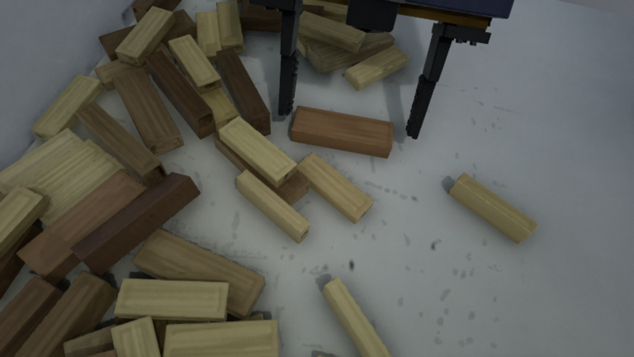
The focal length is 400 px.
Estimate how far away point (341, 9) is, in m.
0.33
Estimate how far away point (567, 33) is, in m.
0.36
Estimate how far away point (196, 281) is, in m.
0.20
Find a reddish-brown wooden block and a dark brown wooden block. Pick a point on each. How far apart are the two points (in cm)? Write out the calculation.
Reddish-brown wooden block: at (351, 127), depth ~ 26.4 cm
Dark brown wooden block: at (158, 211), depth ~ 21.4 cm
Offset in the image plane ~ 11.9 cm
Depth offset = 26.4 - 21.4 = 5.0 cm
Total distance = sqrt(offset in the image plane**2 + depth offset**2) = sqrt(11.9**2 + 5.0**2) = 12.9 cm
